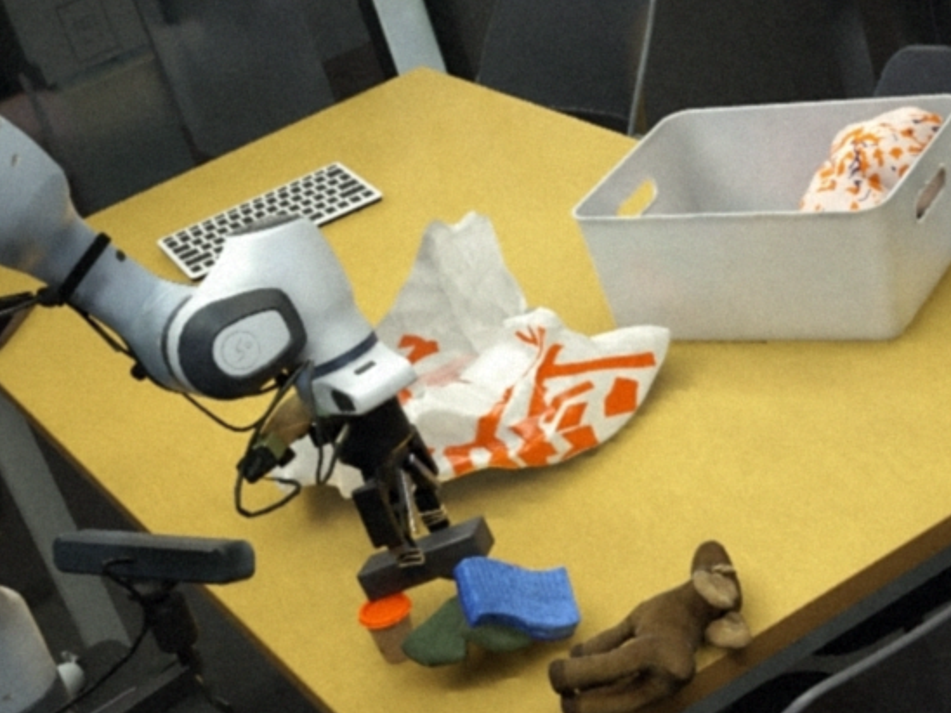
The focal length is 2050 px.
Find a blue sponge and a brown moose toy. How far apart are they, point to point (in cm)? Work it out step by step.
Blue sponge: at (479, 582), depth: about 184.2 cm
Brown moose toy: at (656, 625), depth: about 178.5 cm
Gap in the image plane: about 16.3 cm
Depth gap = 184.2 - 178.5 = 5.7 cm
Distance = sqrt(gap in the image plane^2 + depth gap^2) = sqrt(16.3^2 + 5.7^2) = 17.3 cm
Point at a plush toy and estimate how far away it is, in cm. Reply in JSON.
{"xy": [436, 642], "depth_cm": 184.7}
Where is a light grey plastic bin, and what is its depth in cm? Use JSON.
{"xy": [715, 163], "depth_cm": 253.5}
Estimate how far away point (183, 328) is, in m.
1.751
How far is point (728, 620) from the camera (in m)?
1.837
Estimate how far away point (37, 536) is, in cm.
331.2
